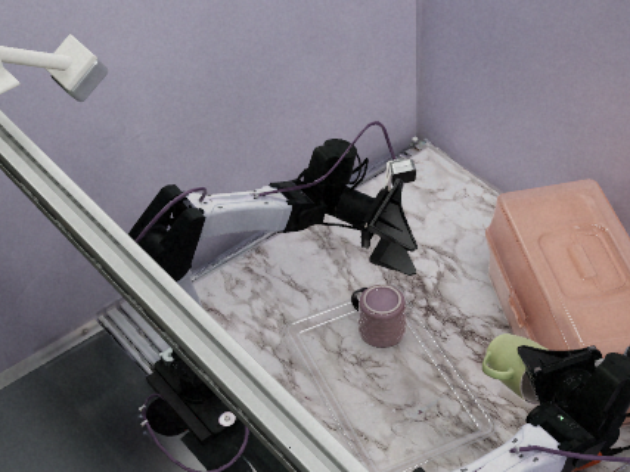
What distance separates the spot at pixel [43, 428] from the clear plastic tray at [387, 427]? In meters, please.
0.61 meters
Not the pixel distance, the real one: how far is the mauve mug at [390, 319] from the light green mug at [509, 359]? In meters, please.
0.37 meters
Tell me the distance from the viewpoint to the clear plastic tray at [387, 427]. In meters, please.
1.80 meters
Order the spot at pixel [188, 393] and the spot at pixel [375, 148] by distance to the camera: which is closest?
the spot at pixel [188, 393]
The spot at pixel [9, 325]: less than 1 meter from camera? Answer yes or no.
no
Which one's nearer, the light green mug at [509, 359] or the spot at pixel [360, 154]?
the light green mug at [509, 359]
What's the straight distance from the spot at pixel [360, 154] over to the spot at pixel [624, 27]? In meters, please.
0.72 meters
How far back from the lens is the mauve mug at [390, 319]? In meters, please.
1.87 meters
